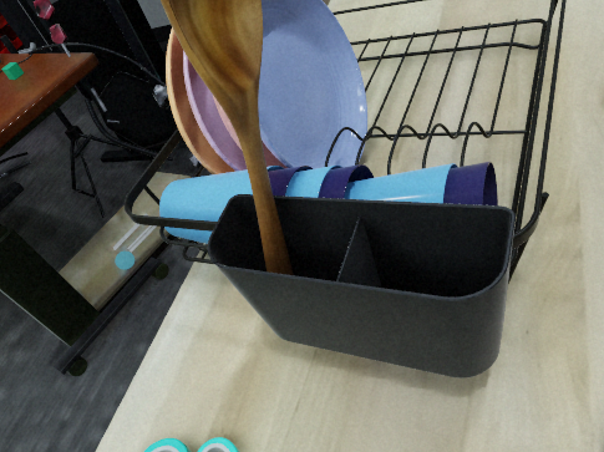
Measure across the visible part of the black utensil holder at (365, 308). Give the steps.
Physical size ~ 13.6 cm
Edge pixels: (228, 279), (506, 293)
Size in pixels = sqrt((506 - 228)**2 + (293 - 279)**2) = 278 px
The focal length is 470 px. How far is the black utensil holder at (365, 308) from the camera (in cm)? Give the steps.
Distance = focal length * physical size / size in pixels = 470 * 13.6 / 278 = 23.0 cm
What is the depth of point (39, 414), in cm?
151.6
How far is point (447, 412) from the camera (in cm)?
29.0
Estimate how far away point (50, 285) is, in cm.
144.0
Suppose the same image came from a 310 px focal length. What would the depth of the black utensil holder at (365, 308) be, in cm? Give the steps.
Distance = focal length * physical size / size in pixels = 310 * 13.6 / 278 = 15.2 cm
